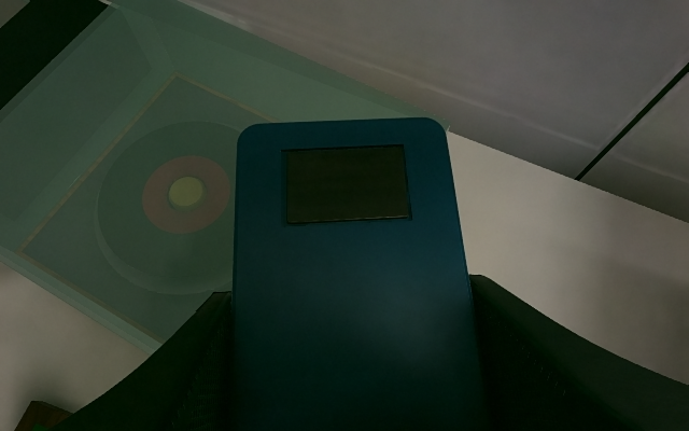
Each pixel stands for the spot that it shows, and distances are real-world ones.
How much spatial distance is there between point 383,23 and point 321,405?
0.244 metres

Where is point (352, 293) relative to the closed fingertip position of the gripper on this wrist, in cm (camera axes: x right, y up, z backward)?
(0.0, 0.7, 1.5)

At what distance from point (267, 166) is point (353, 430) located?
0.063 meters

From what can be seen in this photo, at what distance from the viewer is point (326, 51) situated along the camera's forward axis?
32.4cm

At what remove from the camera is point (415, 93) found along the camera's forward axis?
0.323 meters

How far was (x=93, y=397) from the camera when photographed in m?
0.235

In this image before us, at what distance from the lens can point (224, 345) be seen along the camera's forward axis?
0.323 ft

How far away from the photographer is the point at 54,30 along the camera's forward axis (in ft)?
0.876

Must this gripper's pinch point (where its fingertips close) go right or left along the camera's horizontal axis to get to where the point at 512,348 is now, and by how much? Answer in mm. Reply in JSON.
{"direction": "right", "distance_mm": 30}

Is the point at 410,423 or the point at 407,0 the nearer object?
the point at 410,423

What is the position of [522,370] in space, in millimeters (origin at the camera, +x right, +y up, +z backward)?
(32, -28, -85)

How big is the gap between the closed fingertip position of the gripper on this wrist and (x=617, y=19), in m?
0.200

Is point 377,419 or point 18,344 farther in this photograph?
point 18,344

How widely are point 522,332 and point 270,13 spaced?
29.1 centimetres

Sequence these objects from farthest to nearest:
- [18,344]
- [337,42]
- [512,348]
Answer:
1. [337,42]
2. [18,344]
3. [512,348]

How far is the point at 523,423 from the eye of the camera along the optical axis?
8.6 centimetres

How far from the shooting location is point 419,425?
9.4cm

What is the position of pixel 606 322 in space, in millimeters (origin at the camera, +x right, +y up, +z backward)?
(143, -59, -254)

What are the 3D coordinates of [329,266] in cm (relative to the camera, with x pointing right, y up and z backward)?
(-0.3, -1.2, -10.6)

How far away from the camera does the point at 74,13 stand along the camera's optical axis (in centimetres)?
27.2

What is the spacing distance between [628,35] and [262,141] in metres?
0.202

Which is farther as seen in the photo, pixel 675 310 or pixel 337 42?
pixel 337 42

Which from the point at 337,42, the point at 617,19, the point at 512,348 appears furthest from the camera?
the point at 337,42

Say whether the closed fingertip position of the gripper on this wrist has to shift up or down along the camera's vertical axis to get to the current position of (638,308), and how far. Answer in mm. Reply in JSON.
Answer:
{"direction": "down", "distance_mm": 27}

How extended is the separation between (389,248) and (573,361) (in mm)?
45

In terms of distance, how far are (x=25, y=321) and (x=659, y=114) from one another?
0.363 m

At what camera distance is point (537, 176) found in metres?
0.290
